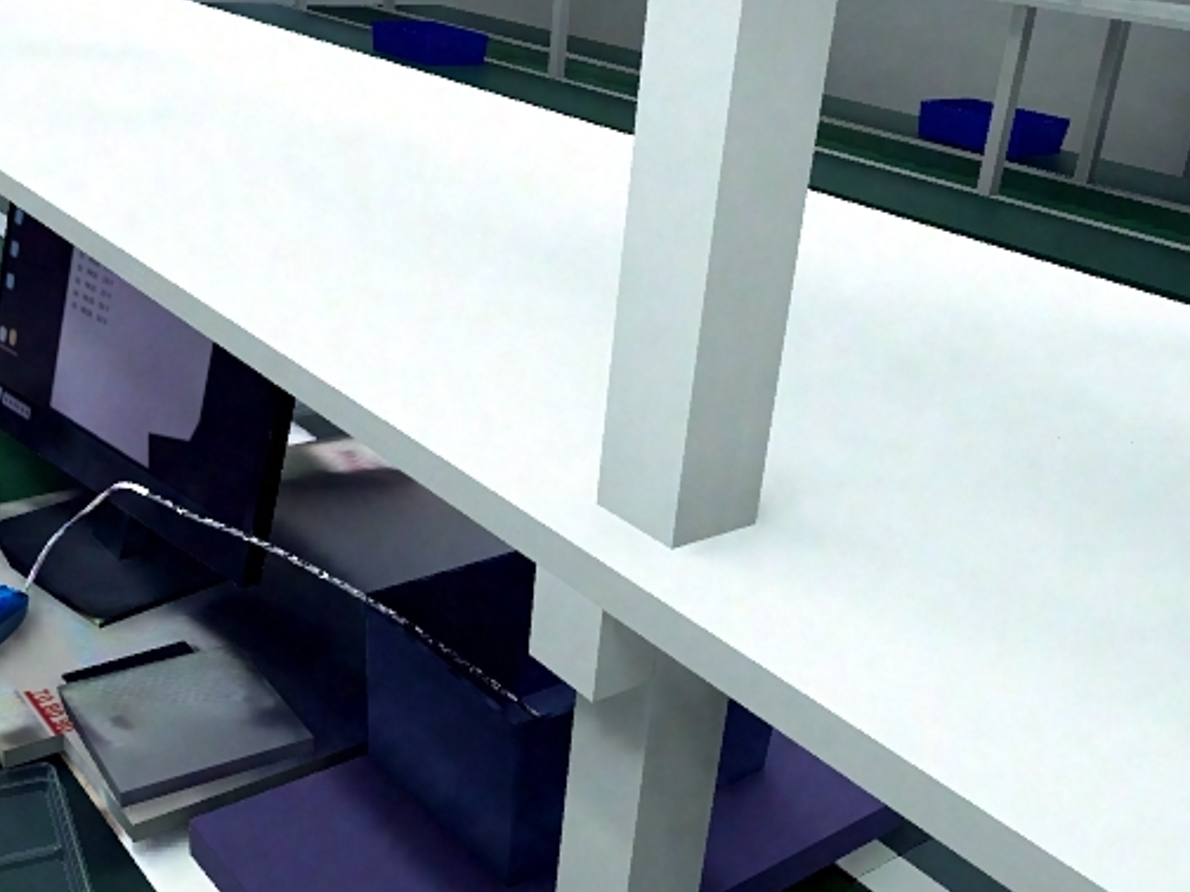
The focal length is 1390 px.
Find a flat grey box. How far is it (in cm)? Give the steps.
Pixel: (171, 709)
Endpoints: (87, 748), (275, 692)
Apparent size = sqrt((275 - 87)**2 + (748 - 692)**2) = 196 px
True size ~ 16.5 cm
Depth = focal length * true size / apparent size = 1390 * 16.5 / 196 = 117.0 cm
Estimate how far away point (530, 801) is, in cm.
102.0
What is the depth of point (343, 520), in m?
1.587
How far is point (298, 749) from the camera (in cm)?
117.1
